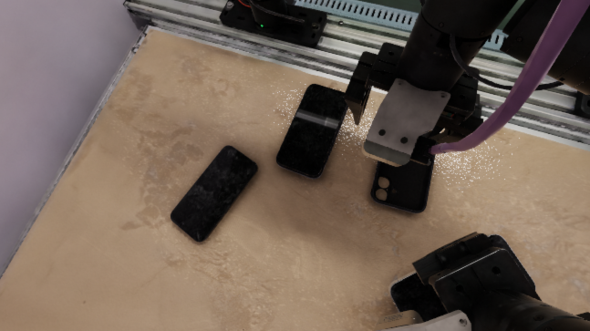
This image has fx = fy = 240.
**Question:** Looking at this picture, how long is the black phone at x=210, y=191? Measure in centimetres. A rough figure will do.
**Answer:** 15 cm

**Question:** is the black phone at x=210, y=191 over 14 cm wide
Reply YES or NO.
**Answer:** NO

